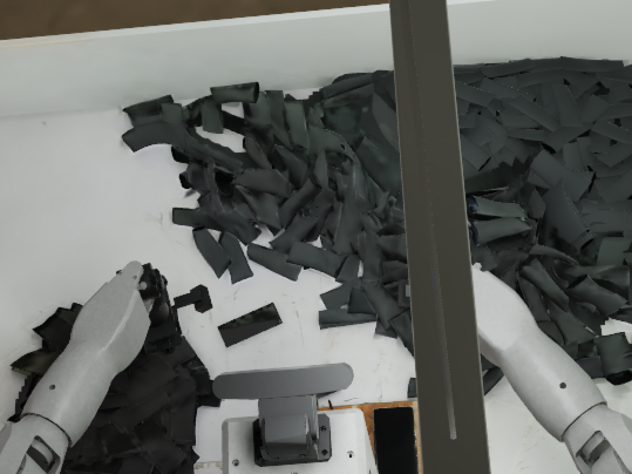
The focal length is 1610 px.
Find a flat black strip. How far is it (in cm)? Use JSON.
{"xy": [262, 317], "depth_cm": 303.2}
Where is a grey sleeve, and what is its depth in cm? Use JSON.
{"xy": [210, 256], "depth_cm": 310.7}
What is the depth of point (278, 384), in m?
2.00
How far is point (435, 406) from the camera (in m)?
1.44
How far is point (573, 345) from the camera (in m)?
2.85
